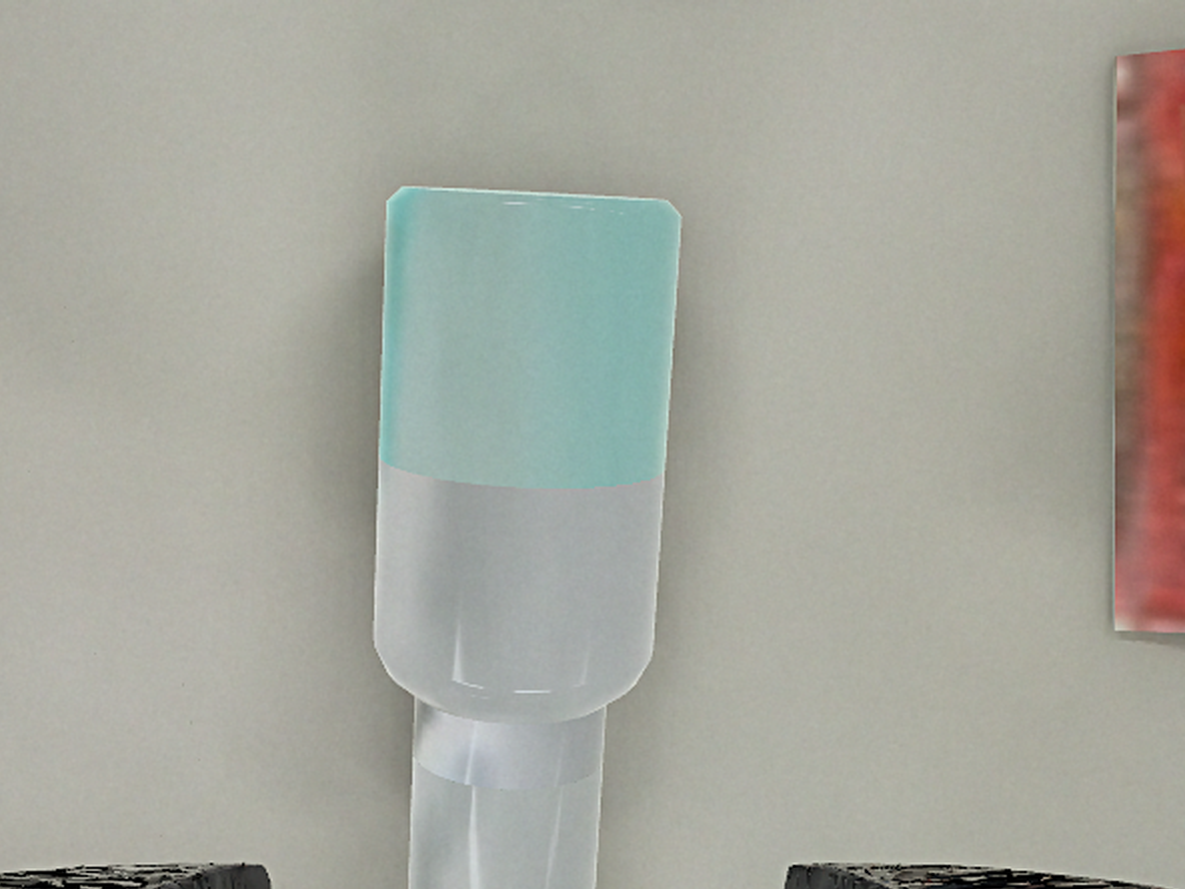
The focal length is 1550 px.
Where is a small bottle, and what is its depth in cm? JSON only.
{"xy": [563, 537], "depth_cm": 19.6}
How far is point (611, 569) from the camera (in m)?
0.20
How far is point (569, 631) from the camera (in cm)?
19.9
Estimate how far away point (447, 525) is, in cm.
19.7
